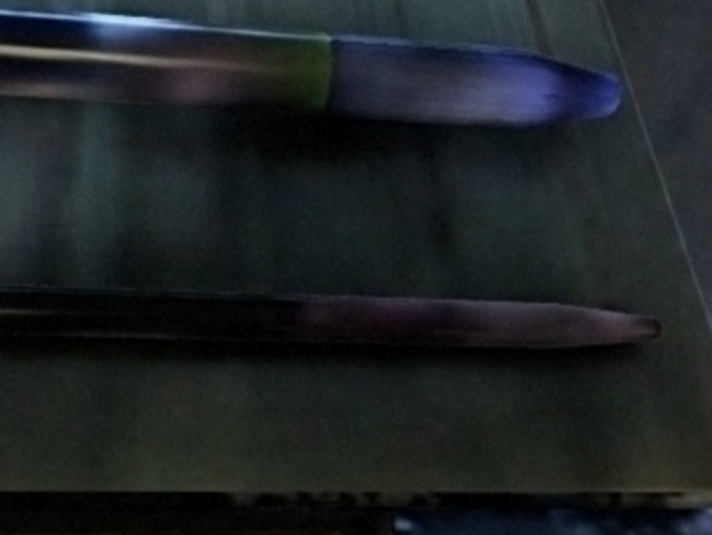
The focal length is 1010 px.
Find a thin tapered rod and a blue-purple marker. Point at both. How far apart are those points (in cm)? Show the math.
Thin tapered rod: pixel (270, 317), depth ≈ 14.7 cm
Blue-purple marker: pixel (155, 53), depth ≈ 16.1 cm
Difference in the image plane ≈ 4.5 cm
Depth difference = 16.1 − 14.7 = 1.4 cm
Straight-line distance = √(difference in the image plane² + depth difference²) = √(4.5² + 1.4²) = 4.7 cm
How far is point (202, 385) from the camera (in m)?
0.146
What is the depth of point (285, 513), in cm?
14.2
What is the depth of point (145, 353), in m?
0.147
